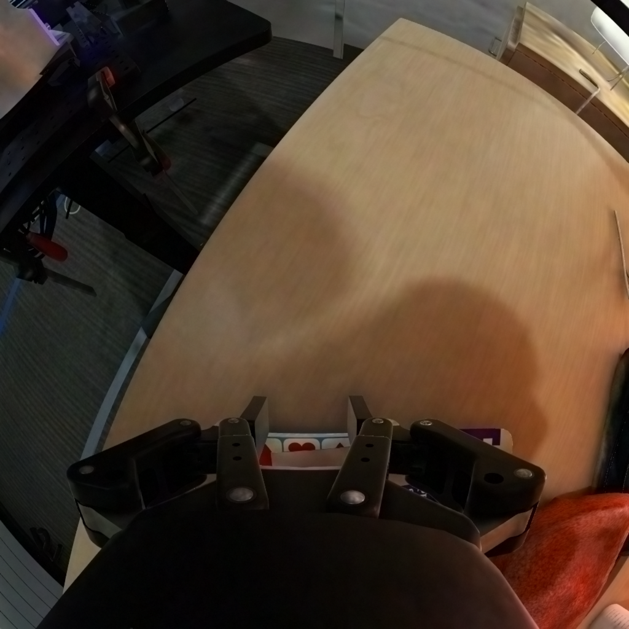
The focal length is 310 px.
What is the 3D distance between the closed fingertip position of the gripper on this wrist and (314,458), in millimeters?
24

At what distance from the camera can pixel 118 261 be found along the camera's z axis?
0.99m

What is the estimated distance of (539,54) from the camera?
31.4 cm

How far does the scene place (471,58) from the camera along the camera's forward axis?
0.792 ft

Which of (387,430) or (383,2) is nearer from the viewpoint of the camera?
(387,430)

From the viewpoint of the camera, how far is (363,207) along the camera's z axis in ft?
0.69

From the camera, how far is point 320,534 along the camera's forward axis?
0.083ft

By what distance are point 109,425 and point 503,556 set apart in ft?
3.90

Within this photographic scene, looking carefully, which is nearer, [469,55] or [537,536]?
[537,536]

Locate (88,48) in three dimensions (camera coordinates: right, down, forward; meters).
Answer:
(-0.318, -0.373, 0.229)

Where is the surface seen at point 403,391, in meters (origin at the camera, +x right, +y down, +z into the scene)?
(0.058, 0.050, 0.190)

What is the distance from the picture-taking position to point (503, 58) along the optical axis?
1.229ft

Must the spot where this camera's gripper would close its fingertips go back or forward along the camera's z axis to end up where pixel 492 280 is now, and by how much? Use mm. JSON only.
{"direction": "forward", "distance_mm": 40}

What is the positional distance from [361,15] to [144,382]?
1493mm

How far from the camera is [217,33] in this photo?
0.758 feet

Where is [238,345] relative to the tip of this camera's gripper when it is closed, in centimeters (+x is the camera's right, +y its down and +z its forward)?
(-4.6, -3.4, 3.6)

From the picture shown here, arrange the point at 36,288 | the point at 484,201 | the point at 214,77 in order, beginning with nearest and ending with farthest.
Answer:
the point at 484,201
the point at 36,288
the point at 214,77

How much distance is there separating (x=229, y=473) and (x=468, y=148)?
0.934 ft

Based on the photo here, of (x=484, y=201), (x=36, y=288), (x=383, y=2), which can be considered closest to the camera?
(x=484, y=201)

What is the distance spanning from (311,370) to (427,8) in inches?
53.22

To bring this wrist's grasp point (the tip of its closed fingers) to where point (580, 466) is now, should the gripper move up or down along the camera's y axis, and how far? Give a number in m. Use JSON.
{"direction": "down", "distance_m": 0.080}

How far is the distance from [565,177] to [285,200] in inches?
11.05

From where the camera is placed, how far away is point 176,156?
1055 mm

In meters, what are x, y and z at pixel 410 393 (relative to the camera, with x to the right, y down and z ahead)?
(0.062, 0.052, 0.190)

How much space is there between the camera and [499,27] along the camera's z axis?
608mm

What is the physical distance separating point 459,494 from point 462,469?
0.01 metres

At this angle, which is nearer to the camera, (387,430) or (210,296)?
(387,430)
